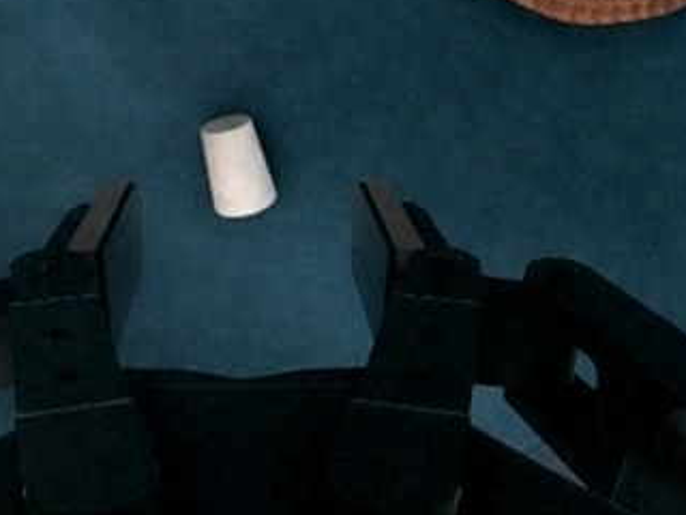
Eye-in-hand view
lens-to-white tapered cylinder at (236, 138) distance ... 21 centimeters.
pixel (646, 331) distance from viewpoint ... 10 centimeters.
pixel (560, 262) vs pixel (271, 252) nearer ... Pixel (560, 262).
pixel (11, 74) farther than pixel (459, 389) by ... 13 centimeters.
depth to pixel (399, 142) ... 23 centimeters.
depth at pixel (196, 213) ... 24 centimeters.
